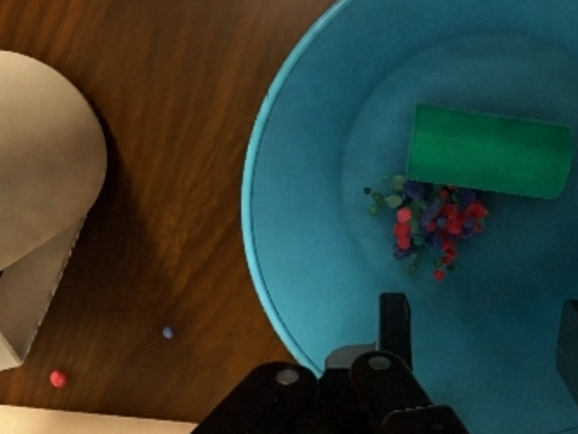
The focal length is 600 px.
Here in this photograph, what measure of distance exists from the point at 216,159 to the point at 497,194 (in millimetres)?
122

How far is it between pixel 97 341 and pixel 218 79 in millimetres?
140

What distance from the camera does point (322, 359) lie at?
218 millimetres

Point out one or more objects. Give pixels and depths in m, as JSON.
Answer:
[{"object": "white pitcher mug", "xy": [9, 135], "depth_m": 0.203}]

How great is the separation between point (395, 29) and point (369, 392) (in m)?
0.14

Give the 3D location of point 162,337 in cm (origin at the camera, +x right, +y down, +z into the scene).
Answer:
(-5.9, 5.8, 29.6)

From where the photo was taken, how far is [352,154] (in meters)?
0.25

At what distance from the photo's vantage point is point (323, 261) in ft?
0.78

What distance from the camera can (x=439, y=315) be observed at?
256 millimetres

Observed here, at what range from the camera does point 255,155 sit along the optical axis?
0.19 m

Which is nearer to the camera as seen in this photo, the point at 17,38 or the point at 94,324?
the point at 17,38

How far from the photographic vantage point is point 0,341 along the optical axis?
20.6 centimetres

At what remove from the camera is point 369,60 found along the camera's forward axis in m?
0.21

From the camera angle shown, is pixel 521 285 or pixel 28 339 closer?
pixel 28 339

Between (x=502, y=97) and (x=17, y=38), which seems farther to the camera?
(x=17, y=38)

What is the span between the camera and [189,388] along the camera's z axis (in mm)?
303

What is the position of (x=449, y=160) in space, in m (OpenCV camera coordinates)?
(0.061, -0.021, 0.218)

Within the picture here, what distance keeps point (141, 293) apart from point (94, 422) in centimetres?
7.2
